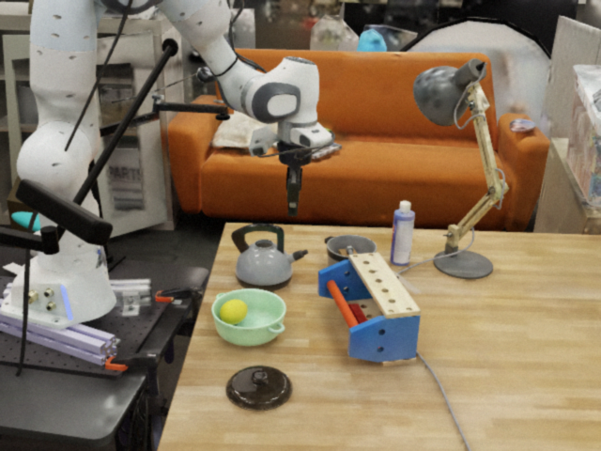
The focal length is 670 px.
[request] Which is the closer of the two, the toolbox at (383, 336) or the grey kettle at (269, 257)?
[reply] the toolbox
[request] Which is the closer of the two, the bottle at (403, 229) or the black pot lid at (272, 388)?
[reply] the black pot lid
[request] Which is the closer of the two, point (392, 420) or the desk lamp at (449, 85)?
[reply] point (392, 420)
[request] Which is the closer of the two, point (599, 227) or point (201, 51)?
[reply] point (201, 51)
